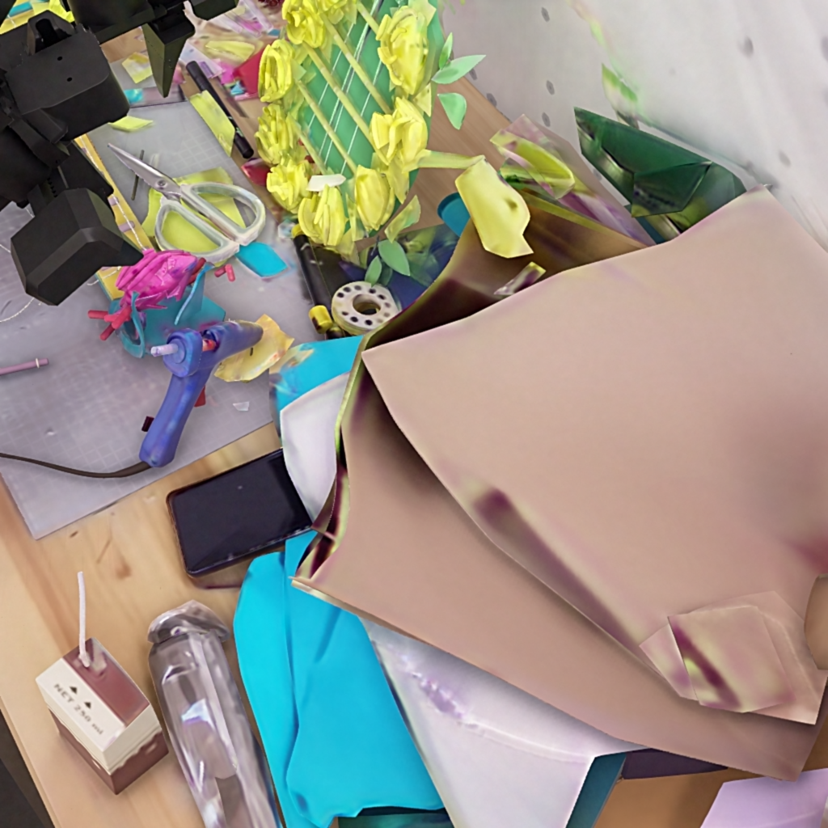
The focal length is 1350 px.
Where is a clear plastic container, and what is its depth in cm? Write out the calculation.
Pixel: (228, 771)
Endpoints: (169, 732), (244, 711)
Span in the image = √((244 - 169)² + (732 - 711)²) = 78 px
True span ≈ 5.0 cm
Depth = focal length × true span / span in the image = 1350 × 5.0 / 78 = 86.5 cm
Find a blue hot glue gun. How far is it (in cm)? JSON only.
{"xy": [158, 449], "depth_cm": 97.8}
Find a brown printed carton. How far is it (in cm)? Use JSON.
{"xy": [102, 699], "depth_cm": 80.3}
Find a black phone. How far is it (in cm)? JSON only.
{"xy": [255, 517], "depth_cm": 94.4}
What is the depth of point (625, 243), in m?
0.90
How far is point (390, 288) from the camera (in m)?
1.07
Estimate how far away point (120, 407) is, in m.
1.03
